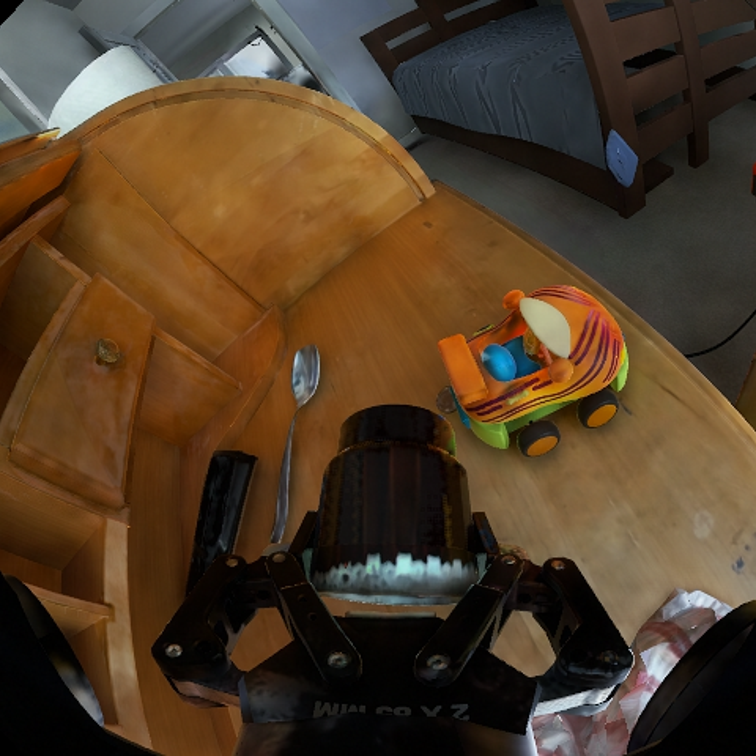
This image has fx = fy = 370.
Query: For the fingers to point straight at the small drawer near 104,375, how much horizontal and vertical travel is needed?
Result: left 219 mm, then up 67 mm
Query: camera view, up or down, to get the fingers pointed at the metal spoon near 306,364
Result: up
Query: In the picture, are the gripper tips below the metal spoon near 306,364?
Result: yes
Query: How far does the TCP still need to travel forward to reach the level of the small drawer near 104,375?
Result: 47 mm
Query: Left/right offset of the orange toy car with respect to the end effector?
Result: right 83 mm
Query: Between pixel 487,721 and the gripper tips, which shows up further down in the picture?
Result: pixel 487,721
